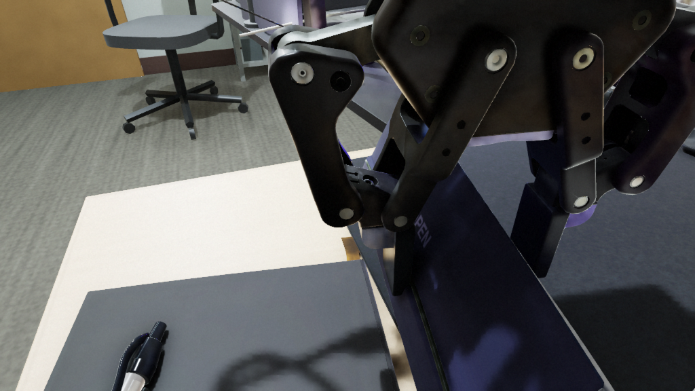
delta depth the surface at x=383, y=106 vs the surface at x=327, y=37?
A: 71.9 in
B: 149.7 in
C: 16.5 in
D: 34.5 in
C
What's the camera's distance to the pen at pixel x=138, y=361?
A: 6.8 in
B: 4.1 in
A
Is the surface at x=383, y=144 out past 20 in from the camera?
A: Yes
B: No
B
